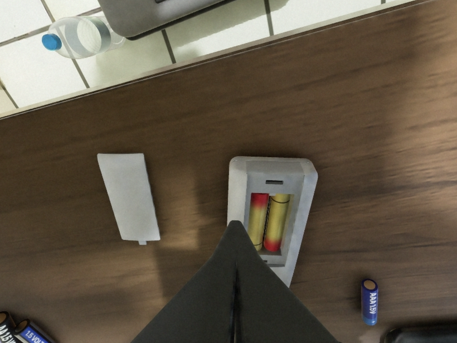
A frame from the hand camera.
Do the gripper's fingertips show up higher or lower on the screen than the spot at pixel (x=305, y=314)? Higher.
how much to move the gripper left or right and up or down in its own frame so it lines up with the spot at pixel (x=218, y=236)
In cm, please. 1 cm left and 4 cm down.
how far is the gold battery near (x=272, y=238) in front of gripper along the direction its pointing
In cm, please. Approximately 2 cm.
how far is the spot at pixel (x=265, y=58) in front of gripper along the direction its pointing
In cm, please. Approximately 4 cm.
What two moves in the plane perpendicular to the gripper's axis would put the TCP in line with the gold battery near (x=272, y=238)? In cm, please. 2 cm right and 3 cm down.
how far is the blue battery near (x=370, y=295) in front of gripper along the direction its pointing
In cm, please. Approximately 3 cm.
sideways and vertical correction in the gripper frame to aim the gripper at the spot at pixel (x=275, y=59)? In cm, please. 2 cm right and 7 cm up.
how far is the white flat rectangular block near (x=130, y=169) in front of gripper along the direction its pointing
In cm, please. Approximately 4 cm.
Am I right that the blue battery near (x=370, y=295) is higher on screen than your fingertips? No.
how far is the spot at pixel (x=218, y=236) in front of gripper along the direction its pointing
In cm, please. Approximately 4 cm.
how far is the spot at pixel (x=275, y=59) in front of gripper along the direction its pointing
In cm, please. Approximately 4 cm.
